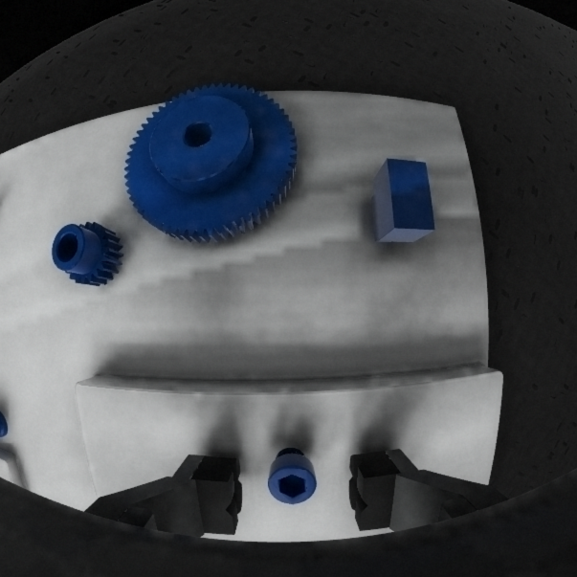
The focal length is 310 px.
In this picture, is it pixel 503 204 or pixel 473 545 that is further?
pixel 503 204

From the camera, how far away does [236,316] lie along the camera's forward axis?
100 mm

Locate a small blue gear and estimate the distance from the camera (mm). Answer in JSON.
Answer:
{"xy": [71, 255], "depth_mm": 89}

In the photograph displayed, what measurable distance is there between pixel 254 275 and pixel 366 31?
141 mm

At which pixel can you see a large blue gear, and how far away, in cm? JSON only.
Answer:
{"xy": [224, 188], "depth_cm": 9.3}

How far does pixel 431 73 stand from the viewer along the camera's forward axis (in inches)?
4.58

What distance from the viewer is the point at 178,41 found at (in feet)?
0.374

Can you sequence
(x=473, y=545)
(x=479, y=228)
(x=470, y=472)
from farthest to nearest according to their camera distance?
(x=479, y=228) > (x=470, y=472) > (x=473, y=545)

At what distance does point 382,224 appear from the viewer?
0.086m

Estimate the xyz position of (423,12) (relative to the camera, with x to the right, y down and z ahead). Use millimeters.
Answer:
(79, -165, 118)

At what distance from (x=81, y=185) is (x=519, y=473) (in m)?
0.242

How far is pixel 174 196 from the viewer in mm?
93

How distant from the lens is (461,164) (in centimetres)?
10.5

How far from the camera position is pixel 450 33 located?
118 mm

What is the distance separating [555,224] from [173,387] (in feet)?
0.602

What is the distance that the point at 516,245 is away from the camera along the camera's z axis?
0.110 metres

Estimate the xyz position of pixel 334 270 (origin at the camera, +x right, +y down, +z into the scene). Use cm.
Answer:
(1.5, -0.6, 10.1)

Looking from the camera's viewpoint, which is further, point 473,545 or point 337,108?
point 337,108

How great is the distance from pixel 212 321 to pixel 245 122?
0.213 feet

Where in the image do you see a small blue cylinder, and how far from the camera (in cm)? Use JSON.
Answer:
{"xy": [286, 468], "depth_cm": 6.9}
